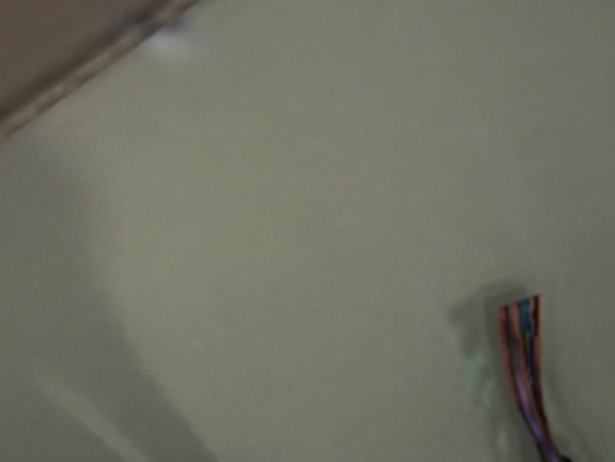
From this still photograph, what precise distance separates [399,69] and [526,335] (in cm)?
5.2

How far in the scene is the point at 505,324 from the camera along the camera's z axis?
0.121m

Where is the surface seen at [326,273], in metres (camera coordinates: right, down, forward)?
(0.002, 0.007, 0.115)

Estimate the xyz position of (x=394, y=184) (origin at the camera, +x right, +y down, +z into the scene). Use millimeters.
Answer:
(13, -8, 112)

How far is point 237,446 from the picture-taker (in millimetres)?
123

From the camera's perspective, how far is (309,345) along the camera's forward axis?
0.119m

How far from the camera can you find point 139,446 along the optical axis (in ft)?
0.392

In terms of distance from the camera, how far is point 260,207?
10.9cm

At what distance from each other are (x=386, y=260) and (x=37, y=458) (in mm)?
74

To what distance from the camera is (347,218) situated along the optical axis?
0.112 meters

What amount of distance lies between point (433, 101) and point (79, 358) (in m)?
0.074

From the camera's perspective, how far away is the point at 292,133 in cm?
10.5

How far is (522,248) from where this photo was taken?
4.73 inches

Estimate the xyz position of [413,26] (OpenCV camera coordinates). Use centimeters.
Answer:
(1.5, -3.1, 10.4)

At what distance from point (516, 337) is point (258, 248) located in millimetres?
47

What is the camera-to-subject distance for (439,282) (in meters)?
0.119
